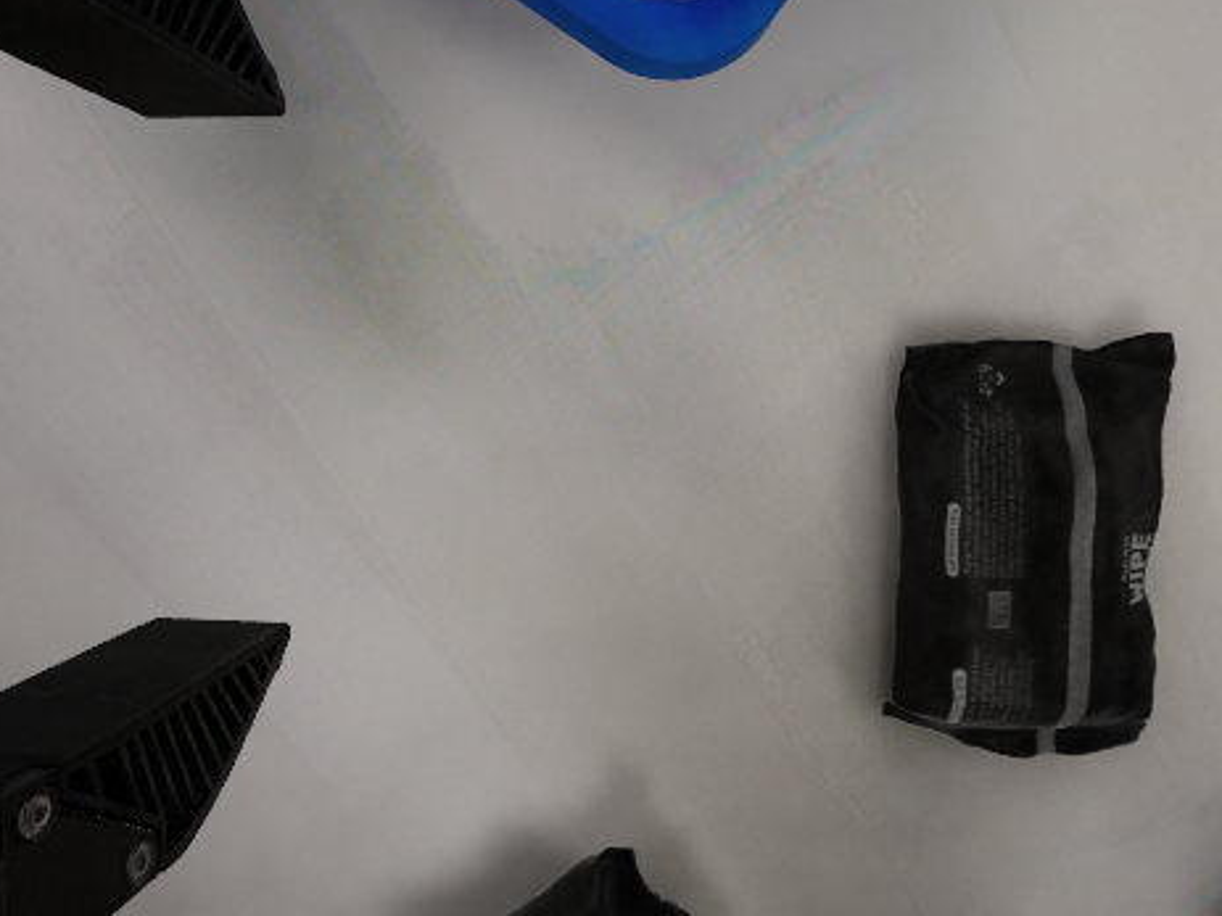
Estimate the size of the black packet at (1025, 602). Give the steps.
Actual size ≈ 13.9 cm
Opposite edges: (1019, 757), (1037, 340)
Size in pixels = √((1037 − 1019)² + (757 − 340)²) = 417 px
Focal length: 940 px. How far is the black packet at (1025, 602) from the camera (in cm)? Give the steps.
Depth = focal length × actual size ÷ size in pixels = 940 × 13.9 ÷ 417 = 31.3 cm
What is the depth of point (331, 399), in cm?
28.3
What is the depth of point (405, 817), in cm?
30.7
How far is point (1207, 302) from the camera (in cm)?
32.1
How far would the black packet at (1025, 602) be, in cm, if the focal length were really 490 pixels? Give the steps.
Depth = focal length × actual size ÷ size in pixels = 490 × 13.9 ÷ 417 = 16.3 cm
